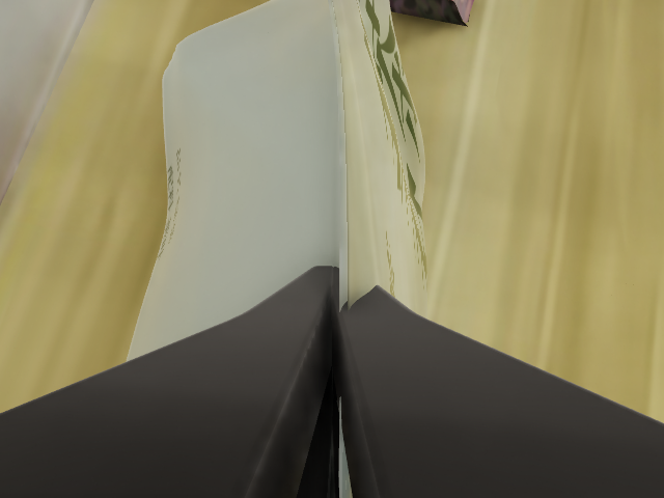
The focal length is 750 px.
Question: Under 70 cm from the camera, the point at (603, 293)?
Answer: yes

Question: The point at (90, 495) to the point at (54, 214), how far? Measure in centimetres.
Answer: 30.6 cm

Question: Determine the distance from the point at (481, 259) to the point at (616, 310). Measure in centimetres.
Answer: 5.7 cm

